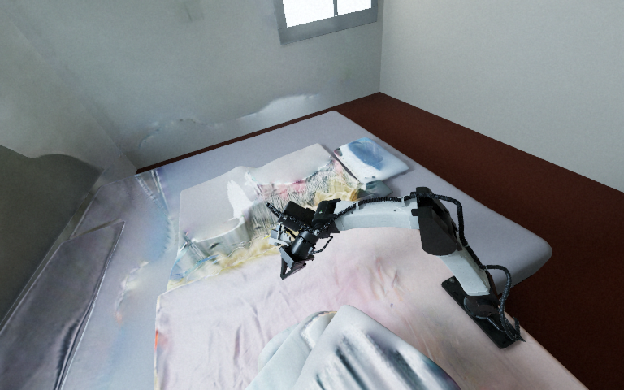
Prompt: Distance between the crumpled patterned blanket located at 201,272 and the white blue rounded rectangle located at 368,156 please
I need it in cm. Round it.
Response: 105 cm

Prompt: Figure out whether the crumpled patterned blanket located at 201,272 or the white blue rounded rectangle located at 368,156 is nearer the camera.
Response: the crumpled patterned blanket

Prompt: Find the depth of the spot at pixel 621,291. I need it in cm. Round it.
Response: 97 cm

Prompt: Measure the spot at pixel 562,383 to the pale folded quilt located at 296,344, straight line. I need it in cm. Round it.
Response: 63 cm

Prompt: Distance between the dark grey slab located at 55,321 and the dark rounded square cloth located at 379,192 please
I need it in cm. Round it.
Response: 148 cm

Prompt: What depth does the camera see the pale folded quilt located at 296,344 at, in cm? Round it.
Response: 55 cm

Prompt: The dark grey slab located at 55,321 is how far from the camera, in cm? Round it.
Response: 89 cm

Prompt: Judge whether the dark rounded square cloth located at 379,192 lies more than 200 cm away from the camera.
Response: no

